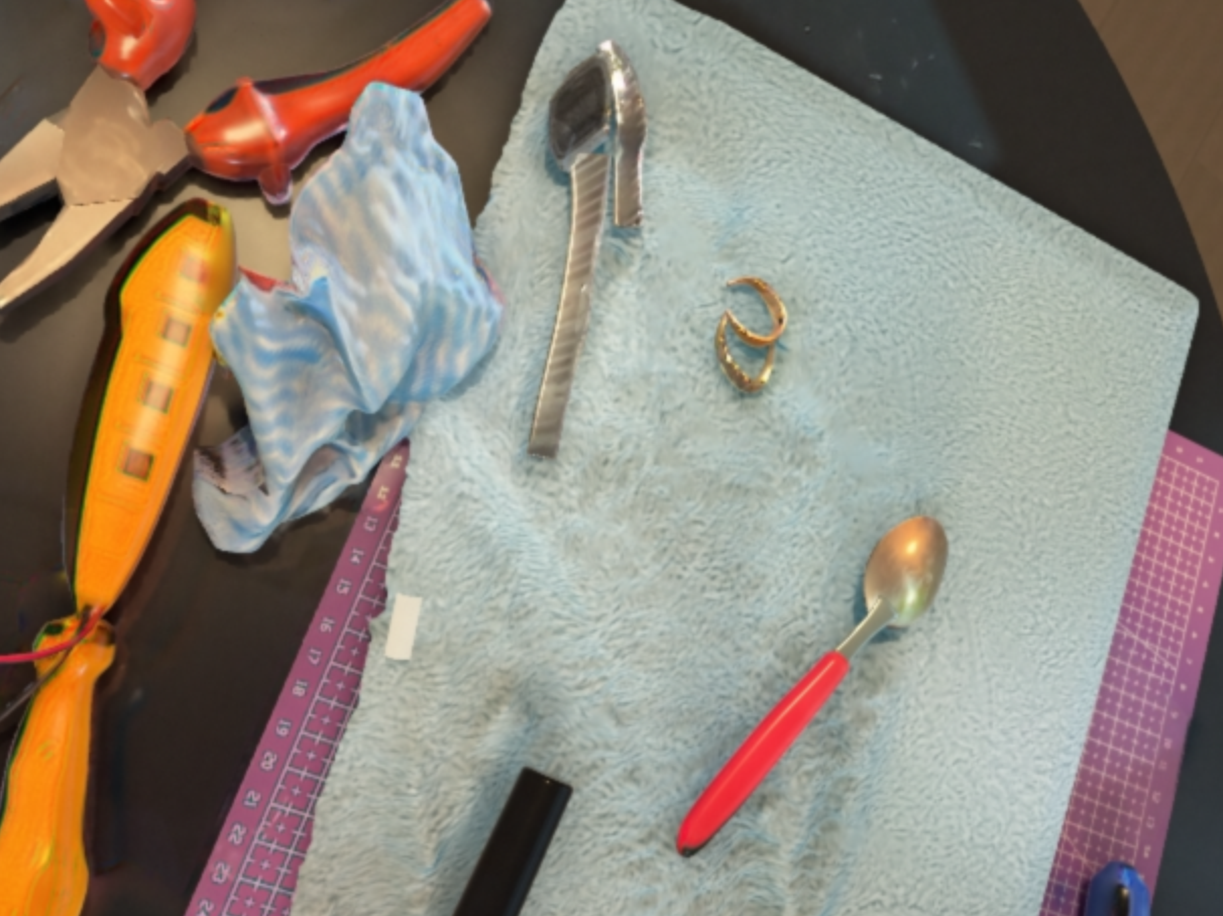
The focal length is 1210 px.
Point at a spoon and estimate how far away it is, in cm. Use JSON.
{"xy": [913, 586], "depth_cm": 39.7}
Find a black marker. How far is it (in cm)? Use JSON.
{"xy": [521, 860], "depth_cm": 32.9}
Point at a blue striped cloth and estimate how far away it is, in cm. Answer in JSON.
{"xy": [360, 263], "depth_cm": 32.8}
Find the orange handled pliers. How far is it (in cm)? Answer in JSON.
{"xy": [128, 35], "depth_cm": 33.6}
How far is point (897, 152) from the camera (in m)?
0.432
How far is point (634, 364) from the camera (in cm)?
38.2
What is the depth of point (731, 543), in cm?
38.2
